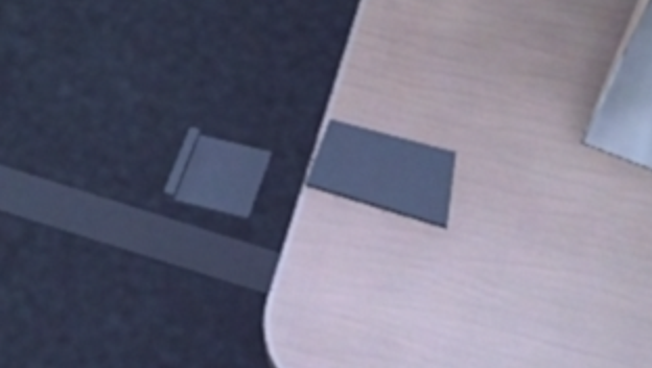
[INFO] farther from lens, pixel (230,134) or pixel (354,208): Pixel (230,134)
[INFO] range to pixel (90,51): 111.2 cm
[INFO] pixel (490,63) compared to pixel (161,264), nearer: Pixel (490,63)
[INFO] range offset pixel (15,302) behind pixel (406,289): 60.0 cm
